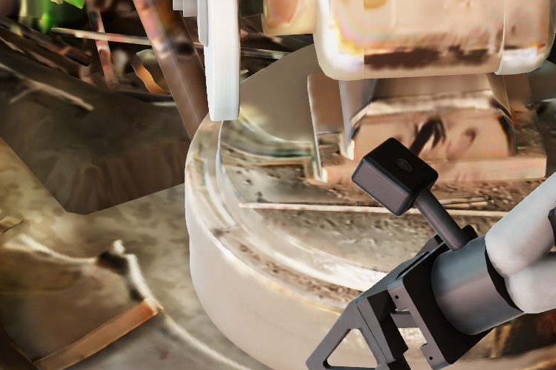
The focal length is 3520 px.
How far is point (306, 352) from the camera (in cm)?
298.6
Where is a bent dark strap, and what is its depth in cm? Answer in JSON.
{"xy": [13, 357], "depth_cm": 302.4}
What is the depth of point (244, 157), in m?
3.053
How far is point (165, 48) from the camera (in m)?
3.196
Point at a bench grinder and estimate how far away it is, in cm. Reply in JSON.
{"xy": [451, 40], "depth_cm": 294.1}
